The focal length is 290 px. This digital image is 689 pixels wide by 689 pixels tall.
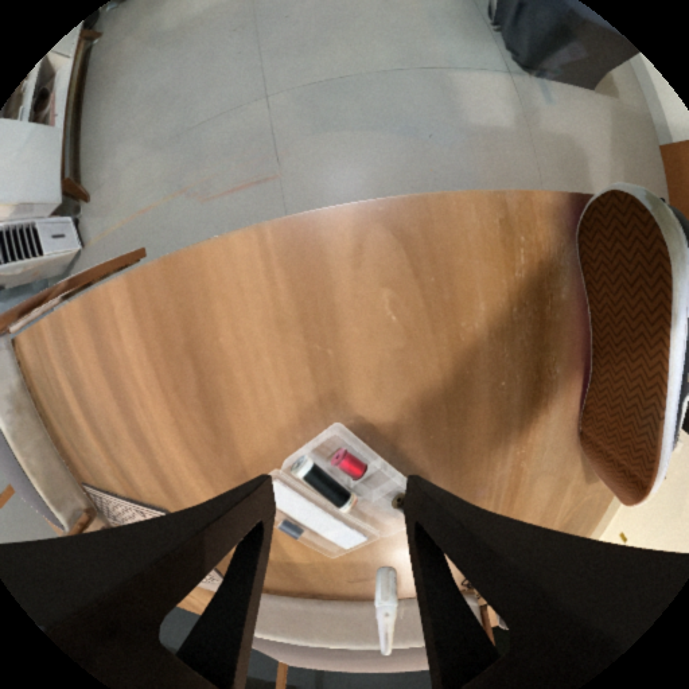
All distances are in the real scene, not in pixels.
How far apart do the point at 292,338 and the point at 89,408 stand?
0.295 meters

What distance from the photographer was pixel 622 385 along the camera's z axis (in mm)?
129

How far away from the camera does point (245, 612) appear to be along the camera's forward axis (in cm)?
4.3

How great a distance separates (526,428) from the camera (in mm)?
201

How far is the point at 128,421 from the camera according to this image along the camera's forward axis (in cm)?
24.2

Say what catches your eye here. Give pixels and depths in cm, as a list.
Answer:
- white glue bottle (382, 595): 23.8 cm
- large black thread spool (324, 482): 21.2 cm
- pink-red thread spool (349, 460): 20.4 cm
- white slatted box (51, 249): 76.4 cm

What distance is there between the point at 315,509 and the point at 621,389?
0.271 meters

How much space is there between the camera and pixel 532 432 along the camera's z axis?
0.661 feet

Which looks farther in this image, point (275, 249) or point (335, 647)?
point (335, 647)

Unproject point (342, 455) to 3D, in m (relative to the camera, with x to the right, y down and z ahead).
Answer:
(-0.002, 0.083, 0.205)

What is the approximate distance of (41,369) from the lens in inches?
9.63

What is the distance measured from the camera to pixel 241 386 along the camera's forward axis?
0.687 ft

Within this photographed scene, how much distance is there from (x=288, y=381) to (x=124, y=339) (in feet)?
0.535

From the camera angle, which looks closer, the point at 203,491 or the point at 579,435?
the point at 579,435

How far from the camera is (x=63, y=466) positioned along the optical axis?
304 mm

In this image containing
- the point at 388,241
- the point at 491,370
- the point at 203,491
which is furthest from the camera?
the point at 203,491

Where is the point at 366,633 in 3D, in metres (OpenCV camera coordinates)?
(0.031, 0.409, 0.258)

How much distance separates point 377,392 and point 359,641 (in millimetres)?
384
